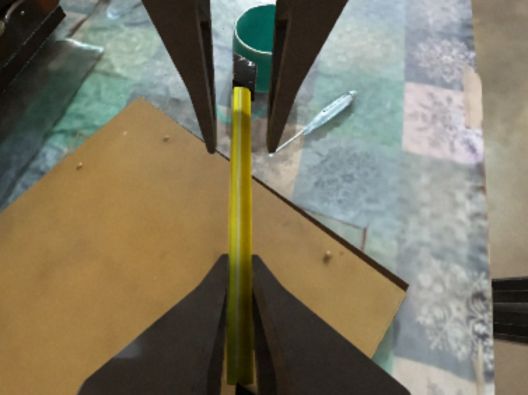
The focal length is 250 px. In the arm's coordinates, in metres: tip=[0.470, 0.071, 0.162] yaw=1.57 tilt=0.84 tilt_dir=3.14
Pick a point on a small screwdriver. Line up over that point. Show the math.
Small screwdriver: pixel (318, 116)
Spot straight below the gripper: (238, 277)
Offset right in the image ≈ 0.081 m
Offset up in the image ≈ 0.157 m
Image right, in the arm's axes = (cos(yaw), sin(yaw)) = (cos(1.57), sin(1.57)) = (0.001, 1.000)
Image up, in the arm's axes = (-sin(yaw), cos(yaw)) = (-1.000, 0.001)
Move = offset right × image right + offset up × image up = 0.081 × (0.001, 1.000) + 0.157 × (-1.000, 0.001) = (-0.157, 0.081) m
Goal = tip + move = (0.470, 0.071) + (-0.157, 0.081) = (0.313, 0.152) m
Distance to move = √((-0.157)² + 0.081²) = 0.177 m
Already lined up (within 0.02 m)? 0.177 ≥ 0.02, so no
